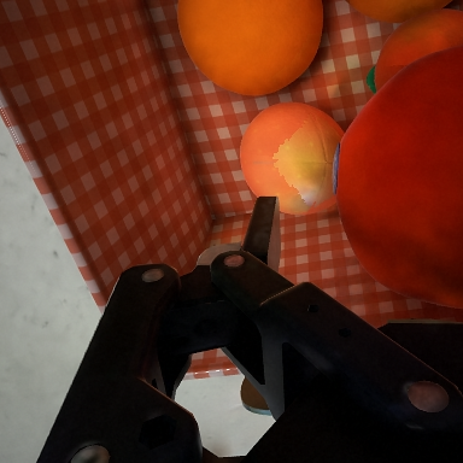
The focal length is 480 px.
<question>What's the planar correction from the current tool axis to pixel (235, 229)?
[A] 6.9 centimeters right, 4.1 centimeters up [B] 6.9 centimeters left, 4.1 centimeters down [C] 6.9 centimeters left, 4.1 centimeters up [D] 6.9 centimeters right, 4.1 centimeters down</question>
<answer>[B]</answer>
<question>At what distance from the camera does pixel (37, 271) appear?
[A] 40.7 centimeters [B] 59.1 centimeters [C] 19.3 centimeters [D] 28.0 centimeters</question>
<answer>[D]</answer>
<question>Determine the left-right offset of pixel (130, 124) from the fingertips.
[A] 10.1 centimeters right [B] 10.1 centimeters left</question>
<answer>[B]</answer>
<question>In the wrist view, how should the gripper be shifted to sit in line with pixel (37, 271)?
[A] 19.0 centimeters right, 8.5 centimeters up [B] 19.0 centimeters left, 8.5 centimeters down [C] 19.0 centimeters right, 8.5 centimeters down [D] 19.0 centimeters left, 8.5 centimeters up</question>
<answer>[B]</answer>
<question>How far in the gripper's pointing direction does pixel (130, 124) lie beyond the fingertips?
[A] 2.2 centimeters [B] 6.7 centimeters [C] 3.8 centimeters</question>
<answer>[A]</answer>
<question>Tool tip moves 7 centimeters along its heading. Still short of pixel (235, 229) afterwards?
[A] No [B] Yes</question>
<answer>[A]</answer>
